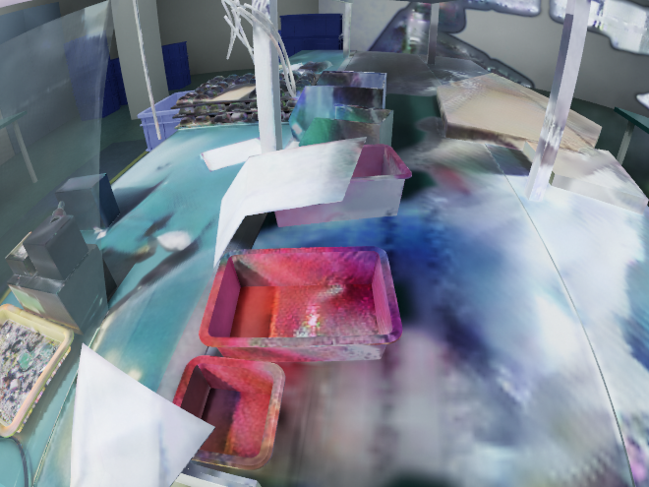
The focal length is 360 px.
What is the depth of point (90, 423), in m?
0.174
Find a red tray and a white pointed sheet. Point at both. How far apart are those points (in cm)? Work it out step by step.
Red tray: at (346, 319), depth ≈ 45.1 cm
White pointed sheet: at (155, 449), depth ≈ 16.2 cm
Gap in the image plane ≈ 11.3 cm
Depth gap = 45.1 − 16.2 = 28.9 cm
Distance = √(gap in the image plane² + depth gap²) = √(11.3² + 28.9²) = 31.0 cm
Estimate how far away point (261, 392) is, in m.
0.363
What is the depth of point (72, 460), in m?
0.180
